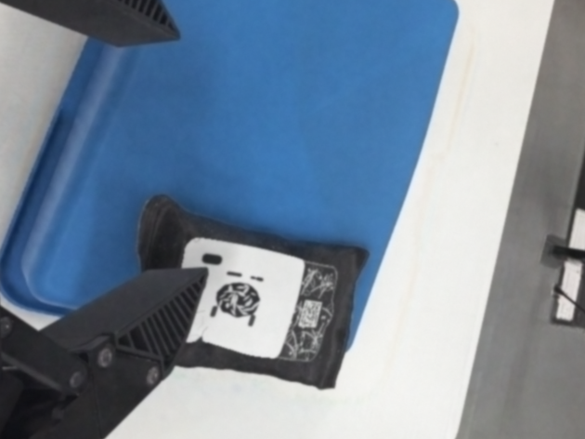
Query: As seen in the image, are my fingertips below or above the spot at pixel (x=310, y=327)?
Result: Above.
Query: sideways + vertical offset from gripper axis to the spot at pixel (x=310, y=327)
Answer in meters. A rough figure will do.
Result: 0.04 right, then 0.10 down
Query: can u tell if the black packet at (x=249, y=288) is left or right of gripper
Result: right
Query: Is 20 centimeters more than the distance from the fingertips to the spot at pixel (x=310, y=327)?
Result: Yes.
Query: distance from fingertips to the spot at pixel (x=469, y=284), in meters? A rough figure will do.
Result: 0.34
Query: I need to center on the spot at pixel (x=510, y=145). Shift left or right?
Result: right
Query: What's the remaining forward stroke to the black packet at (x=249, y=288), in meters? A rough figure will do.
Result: 0.03
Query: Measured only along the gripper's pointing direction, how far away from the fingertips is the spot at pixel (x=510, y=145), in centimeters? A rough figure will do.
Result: 30
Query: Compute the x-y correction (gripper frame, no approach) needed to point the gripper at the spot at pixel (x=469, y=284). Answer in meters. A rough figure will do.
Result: 0.16 right, then 0.13 down
